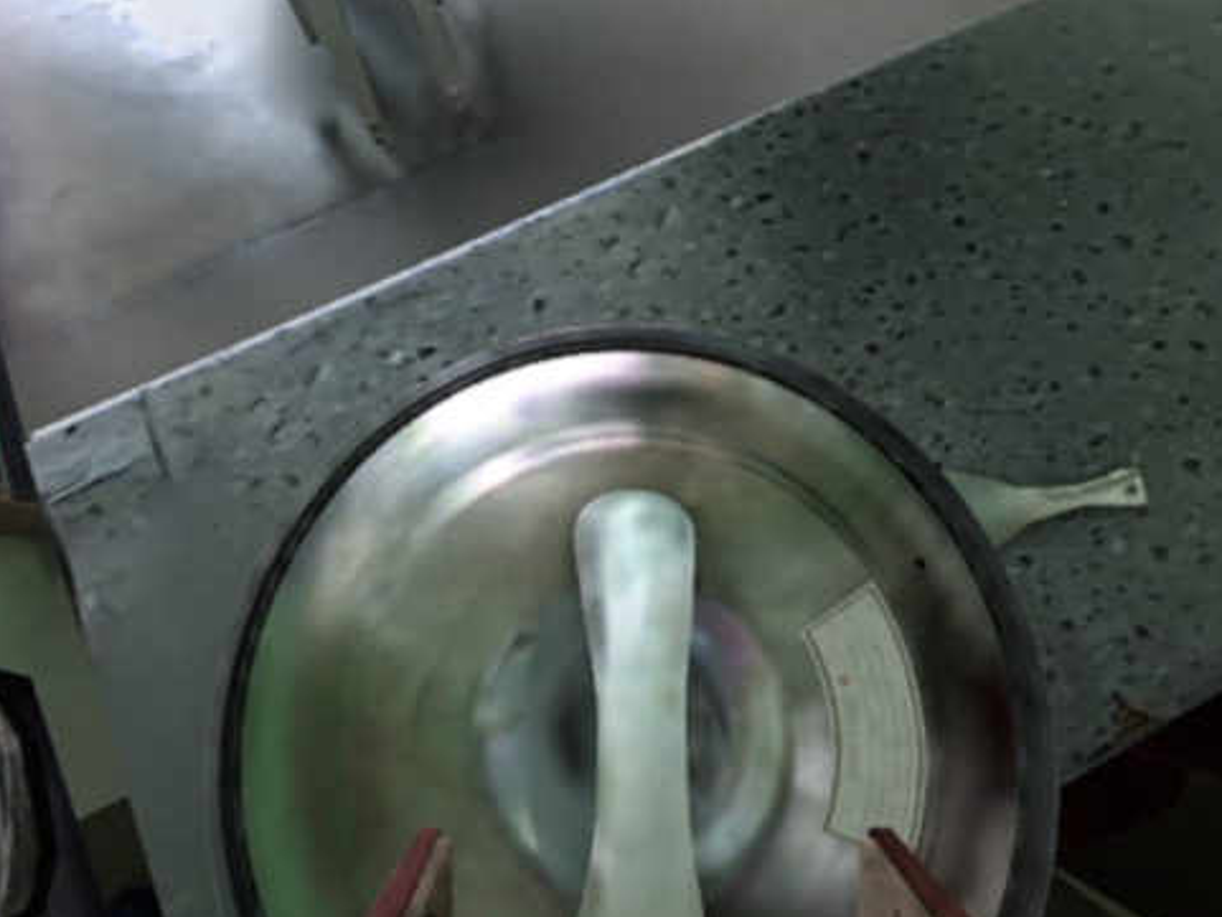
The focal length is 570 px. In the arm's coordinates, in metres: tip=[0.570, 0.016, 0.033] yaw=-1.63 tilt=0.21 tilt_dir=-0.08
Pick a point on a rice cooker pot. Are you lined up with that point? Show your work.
Rice cooker pot: pixel (1040, 768)
Where the gripper would land: (631, 778)
Gap right in the image: about 0.150 m
Gap up in the image: about -0.016 m
Image right, in the arm's axes = (cos(yaw), sin(yaw)) = (cos(-1.63), sin(-1.63)) = (-0.059, -0.998)
Image up, in the arm's axes = (-sin(yaw), cos(yaw)) = (0.998, -0.059)
Move = gap right * image right + gap up * image up = 0.150 * (-0.059, -0.998) + (-0.016) * (0.998, -0.059) = (-0.025, -0.149) m
Goal = tip + move = (0.570, 0.016) + (-0.025, -0.149) = (0.545, -0.133) m
Length of the move = sqrt((-0.025)^2 + (-0.149)^2) = 0.151 m
Lined up (within 0.02 m)? 0.151 >= 0.02, so no
